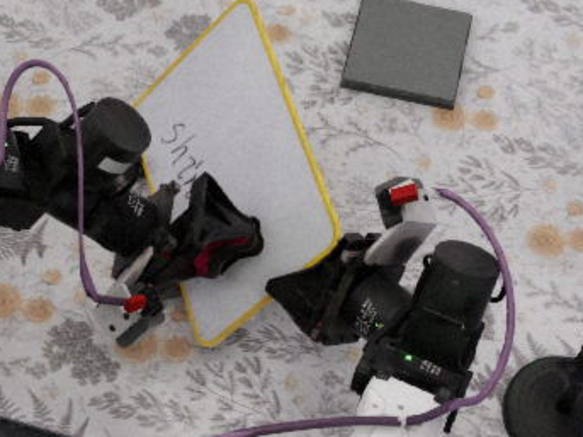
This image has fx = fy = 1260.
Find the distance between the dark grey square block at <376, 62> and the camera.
about 142 cm
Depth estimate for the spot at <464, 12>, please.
about 146 cm
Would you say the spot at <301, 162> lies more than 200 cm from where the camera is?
no
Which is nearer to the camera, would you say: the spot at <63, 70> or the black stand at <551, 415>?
the black stand at <551, 415>
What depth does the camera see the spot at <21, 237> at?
about 132 cm
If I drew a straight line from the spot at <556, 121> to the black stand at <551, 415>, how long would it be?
about 36 cm
